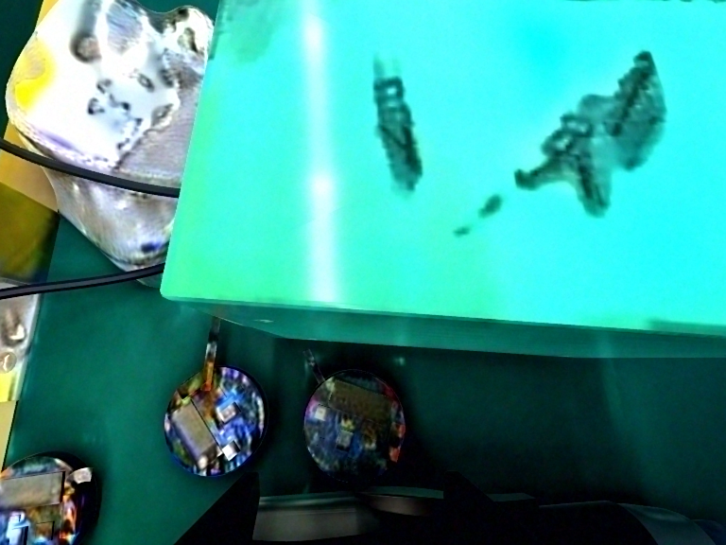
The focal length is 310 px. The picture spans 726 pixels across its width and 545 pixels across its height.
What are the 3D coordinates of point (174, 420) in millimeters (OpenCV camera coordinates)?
(-84, 65, 127)

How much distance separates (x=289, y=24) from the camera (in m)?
0.079

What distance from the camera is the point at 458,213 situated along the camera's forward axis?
67 millimetres

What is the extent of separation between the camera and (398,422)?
137mm

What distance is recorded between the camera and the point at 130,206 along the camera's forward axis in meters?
0.150

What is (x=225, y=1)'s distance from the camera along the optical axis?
0.261ft

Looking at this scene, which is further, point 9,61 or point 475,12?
point 9,61

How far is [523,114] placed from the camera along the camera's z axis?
0.076m

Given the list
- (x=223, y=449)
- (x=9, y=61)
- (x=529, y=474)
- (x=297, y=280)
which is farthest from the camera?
(x=9, y=61)

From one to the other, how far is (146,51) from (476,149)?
8.11 inches

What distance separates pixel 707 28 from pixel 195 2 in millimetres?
283

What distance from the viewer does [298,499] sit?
11.8 centimetres

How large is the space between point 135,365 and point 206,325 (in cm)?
3.9

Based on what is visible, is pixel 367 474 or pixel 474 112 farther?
pixel 367 474

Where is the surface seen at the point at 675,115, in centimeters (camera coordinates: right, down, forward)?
(7.2, -3.7, 8.0)

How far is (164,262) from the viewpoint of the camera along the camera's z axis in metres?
0.148

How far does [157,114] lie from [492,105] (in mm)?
179

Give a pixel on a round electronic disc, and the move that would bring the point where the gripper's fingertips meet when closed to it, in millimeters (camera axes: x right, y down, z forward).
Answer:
(364, 423), offset (4, -1, 38)
